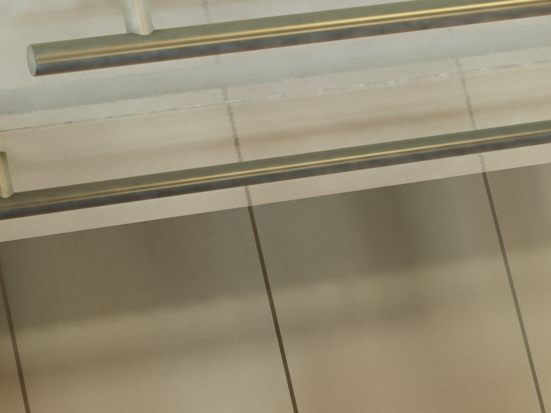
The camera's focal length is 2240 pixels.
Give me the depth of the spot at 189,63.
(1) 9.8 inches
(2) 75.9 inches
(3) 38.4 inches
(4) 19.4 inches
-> 3
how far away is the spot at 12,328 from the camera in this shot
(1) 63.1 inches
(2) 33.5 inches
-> 1
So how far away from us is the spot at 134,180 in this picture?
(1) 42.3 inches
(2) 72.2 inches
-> 1
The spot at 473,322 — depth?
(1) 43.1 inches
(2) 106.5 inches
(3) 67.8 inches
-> 3
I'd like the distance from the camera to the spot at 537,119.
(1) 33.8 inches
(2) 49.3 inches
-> 2
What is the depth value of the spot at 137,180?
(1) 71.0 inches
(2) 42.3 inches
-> 2
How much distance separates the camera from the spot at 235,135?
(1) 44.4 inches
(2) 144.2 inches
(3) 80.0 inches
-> 1
